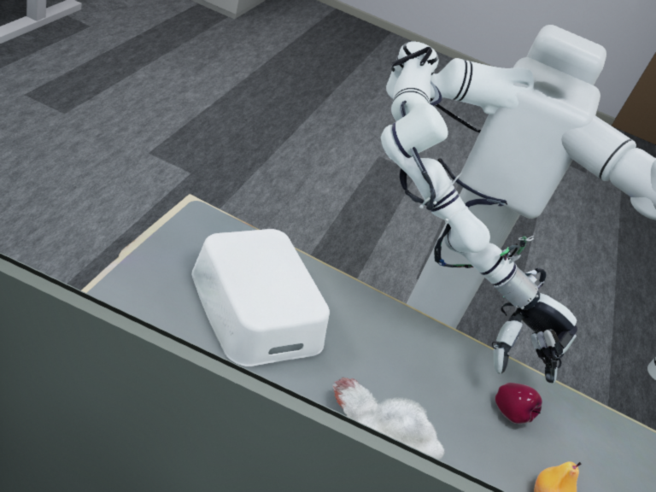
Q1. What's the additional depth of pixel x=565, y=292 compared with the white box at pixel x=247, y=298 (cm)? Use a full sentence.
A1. Taking the white box at pixel x=247, y=298 as the reference, pixel x=565, y=292 is farther away by 181cm.

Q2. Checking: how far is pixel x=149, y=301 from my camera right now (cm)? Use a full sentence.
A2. The depth of pixel x=149, y=301 is 136cm.

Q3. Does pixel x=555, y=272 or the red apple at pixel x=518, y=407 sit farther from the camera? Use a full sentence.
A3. Of the pair pixel x=555, y=272 and the red apple at pixel x=518, y=407, the one farther out is pixel x=555, y=272.

